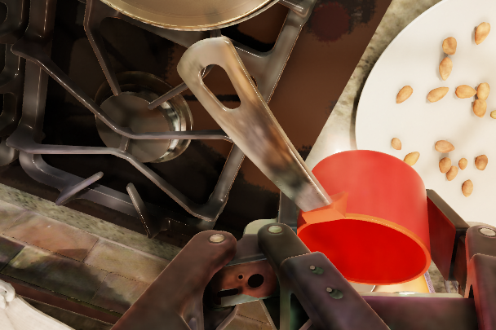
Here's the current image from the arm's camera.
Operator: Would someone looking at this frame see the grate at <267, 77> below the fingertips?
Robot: No
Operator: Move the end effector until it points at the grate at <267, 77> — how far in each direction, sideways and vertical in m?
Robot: 0.049 metres to the left, then 0.041 metres up
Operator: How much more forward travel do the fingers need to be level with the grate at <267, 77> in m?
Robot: About 0.185 metres
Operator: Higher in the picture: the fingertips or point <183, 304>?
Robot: The fingertips
